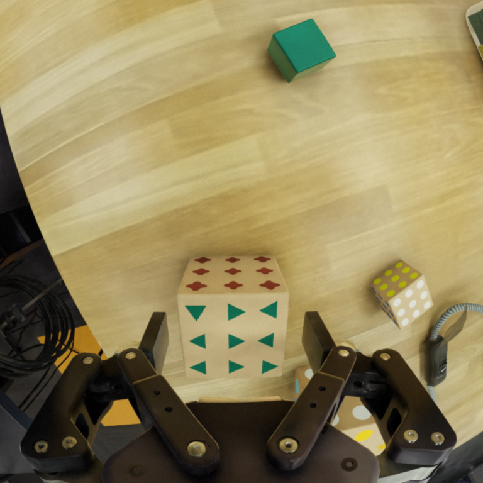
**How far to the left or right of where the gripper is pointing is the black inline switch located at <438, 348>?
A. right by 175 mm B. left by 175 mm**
A

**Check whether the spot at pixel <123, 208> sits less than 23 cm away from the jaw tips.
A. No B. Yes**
B

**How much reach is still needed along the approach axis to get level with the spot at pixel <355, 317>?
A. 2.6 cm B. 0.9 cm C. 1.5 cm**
A

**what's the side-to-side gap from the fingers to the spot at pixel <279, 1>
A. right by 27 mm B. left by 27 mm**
A

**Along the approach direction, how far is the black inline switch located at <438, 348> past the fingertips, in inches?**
0.4 in

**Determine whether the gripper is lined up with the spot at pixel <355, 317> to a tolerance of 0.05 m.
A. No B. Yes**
A

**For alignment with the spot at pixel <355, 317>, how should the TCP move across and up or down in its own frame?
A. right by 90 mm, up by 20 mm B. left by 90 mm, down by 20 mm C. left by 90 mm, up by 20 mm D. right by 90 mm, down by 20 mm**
D

